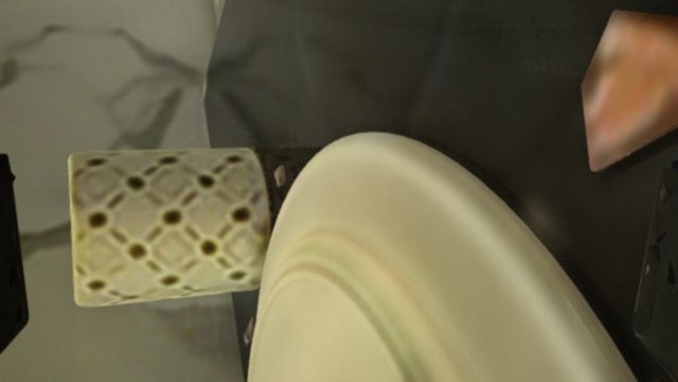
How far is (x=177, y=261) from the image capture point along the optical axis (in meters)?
0.324

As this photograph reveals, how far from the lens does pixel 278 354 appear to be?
0.270 m

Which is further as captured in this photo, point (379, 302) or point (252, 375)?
point (252, 375)

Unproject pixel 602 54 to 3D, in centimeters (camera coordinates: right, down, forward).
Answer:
(4.8, -2.5, 12.1)

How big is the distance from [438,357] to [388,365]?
2.1 cm

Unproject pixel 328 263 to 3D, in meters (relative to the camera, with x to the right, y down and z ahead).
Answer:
(-0.003, 0.023, 0.213)

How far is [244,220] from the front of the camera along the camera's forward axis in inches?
13.10

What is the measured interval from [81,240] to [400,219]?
18.1cm

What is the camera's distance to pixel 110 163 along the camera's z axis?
0.325 m

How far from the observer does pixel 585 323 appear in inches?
5.02

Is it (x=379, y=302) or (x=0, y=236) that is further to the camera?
(x=379, y=302)

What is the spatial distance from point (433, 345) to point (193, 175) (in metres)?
0.202

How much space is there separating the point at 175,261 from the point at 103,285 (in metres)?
0.035

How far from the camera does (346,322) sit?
200 millimetres

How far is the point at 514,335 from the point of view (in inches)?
5.59

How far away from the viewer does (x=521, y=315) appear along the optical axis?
0.462 feet

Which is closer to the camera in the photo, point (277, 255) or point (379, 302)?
point (379, 302)
